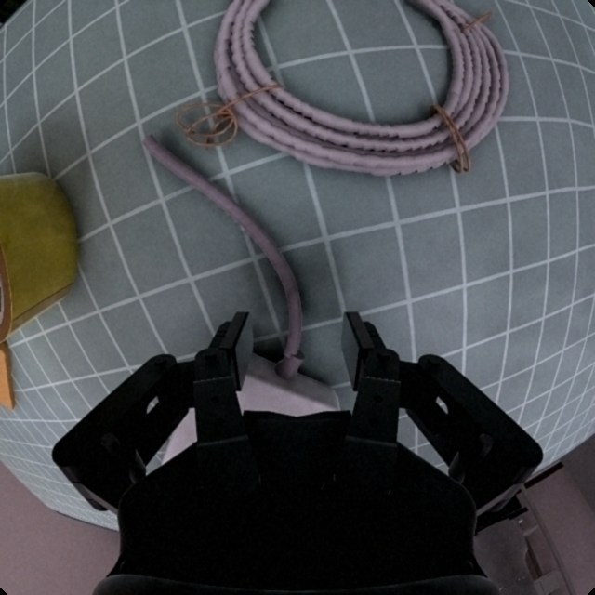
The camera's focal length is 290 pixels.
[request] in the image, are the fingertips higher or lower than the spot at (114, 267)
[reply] lower
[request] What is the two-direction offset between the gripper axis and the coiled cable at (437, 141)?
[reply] right by 69 mm, up by 97 mm
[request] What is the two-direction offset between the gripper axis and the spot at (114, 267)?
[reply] left by 112 mm, up by 30 mm
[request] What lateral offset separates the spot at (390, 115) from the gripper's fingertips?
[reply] right by 48 mm
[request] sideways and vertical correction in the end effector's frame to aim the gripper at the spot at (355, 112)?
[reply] right by 29 mm, up by 110 mm
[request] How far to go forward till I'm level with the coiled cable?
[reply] 11 mm
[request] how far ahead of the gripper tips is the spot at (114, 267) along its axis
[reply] 22 mm
